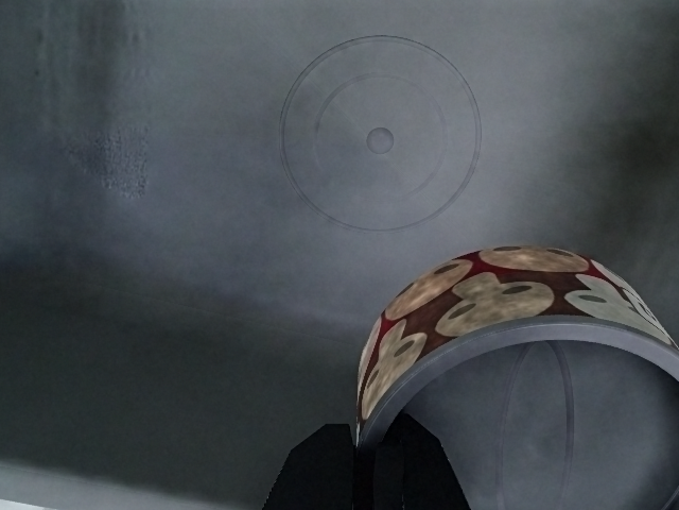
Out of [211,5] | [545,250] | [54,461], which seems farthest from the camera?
[211,5]

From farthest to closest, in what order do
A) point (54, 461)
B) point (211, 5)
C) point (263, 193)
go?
1. point (263, 193)
2. point (211, 5)
3. point (54, 461)

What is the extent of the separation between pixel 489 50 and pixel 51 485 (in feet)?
0.524

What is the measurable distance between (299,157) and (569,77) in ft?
0.267

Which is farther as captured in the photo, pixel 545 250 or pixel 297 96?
pixel 297 96

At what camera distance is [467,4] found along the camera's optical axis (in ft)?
0.620

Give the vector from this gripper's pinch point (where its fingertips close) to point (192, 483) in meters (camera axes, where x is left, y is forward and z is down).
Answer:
(0.043, 0.049, 0.021)

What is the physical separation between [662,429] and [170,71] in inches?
6.08

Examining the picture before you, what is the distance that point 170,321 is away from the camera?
22.0 cm

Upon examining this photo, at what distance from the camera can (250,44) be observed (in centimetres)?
19.5

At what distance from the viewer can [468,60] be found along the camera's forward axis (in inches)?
7.69

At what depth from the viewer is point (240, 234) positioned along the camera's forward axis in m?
0.219

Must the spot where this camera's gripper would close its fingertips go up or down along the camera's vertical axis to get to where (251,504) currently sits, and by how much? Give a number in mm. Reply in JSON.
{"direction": "down", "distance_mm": 26}

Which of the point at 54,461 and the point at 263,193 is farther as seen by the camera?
the point at 263,193

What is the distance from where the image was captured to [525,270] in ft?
0.401

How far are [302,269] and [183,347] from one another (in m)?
0.044

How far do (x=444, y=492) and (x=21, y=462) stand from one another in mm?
114

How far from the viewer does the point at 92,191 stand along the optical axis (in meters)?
0.214

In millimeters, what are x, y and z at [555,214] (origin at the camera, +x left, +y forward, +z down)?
(-67, 214, -13)

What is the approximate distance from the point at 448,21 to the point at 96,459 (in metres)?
0.147

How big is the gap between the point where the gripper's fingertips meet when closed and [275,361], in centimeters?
9.6

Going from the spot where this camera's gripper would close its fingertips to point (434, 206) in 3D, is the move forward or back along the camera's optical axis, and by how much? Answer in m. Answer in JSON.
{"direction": "forward", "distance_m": 0.088}

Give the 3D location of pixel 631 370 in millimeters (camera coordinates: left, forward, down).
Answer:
(-50, 117, 20)

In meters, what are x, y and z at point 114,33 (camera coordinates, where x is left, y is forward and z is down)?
(0.062, 0.194, -0.061)

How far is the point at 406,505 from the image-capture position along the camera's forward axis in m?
0.098

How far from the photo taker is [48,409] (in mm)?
182

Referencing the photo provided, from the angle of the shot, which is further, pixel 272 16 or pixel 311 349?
pixel 311 349
